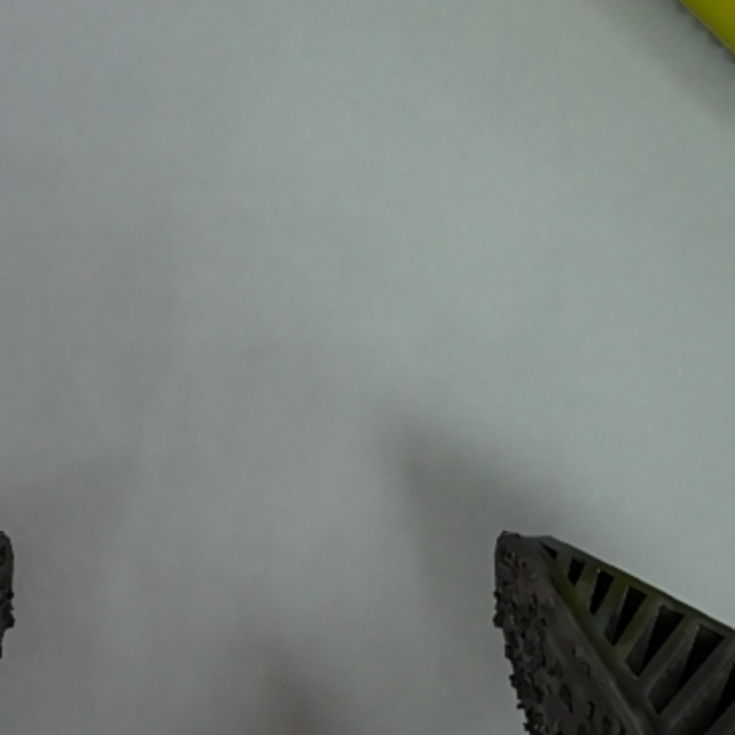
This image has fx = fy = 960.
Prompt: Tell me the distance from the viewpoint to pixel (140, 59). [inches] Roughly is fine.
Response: 6 in

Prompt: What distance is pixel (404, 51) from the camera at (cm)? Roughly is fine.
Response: 15 cm

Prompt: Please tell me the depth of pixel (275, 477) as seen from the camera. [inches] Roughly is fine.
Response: 6 in

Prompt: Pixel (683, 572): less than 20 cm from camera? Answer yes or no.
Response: Yes

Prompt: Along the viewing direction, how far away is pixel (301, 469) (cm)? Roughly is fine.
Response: 15 cm

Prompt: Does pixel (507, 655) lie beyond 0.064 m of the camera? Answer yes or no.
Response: Yes

